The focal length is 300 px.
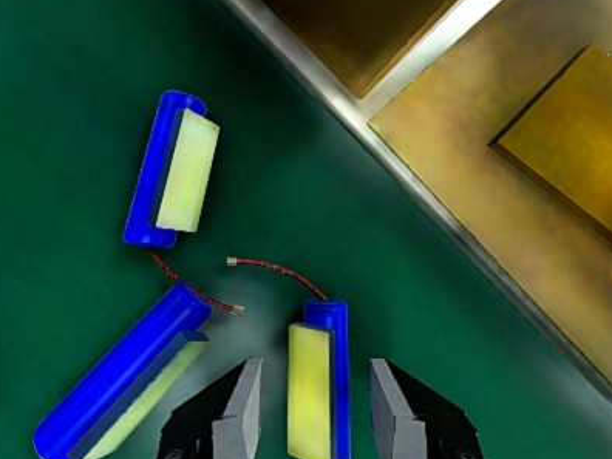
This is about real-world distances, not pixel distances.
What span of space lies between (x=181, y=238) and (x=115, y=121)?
0.063 metres

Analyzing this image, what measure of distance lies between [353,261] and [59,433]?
0.127m

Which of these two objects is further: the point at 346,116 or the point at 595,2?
the point at 595,2

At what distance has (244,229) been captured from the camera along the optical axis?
0.483ft

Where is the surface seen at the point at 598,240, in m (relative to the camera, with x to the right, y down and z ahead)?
(0.172, 0.003, 0.176)

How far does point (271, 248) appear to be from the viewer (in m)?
0.150

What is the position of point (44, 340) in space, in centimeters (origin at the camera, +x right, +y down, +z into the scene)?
(-10.5, 4.2, 13.2)

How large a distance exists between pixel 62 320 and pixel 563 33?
0.319m

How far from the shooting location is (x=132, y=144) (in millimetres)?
136

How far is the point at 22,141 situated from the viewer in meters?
0.127

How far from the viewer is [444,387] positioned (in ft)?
0.554

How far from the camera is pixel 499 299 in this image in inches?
6.96

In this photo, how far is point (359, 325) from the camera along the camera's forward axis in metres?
0.159

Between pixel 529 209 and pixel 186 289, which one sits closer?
pixel 186 289

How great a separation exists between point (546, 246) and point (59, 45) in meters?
0.269

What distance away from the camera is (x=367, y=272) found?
160 millimetres
